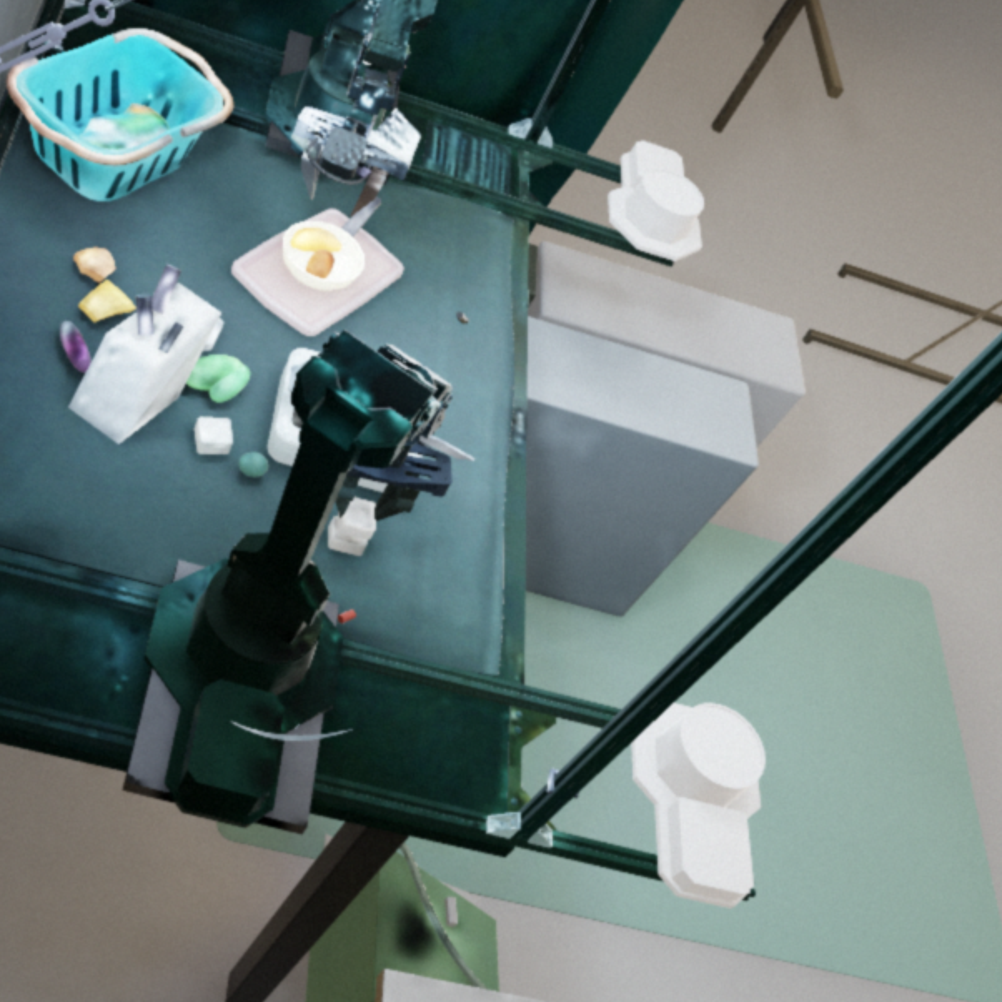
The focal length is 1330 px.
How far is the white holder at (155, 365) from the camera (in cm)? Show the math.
Physical span ~ 19.3 cm
Edge pixels: (97, 429), (193, 293)
Span in pixels = sqrt((193 - 97)**2 + (429 - 293)**2) = 166 px
Distance = focal length * physical span / span in pixels = 1330 * 19.3 / 166 = 154.6 cm
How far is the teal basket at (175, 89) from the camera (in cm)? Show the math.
Physical span ~ 26.7 cm
Edge pixels: (34, 148), (206, 62)
Span in pixels = sqrt((206 - 34)**2 + (148 - 62)**2) = 192 px
Distance = focal length * physical span / span in pixels = 1330 * 26.7 / 192 = 185.0 cm
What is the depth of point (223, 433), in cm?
157.0
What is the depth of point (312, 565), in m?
1.25
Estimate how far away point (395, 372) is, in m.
1.06
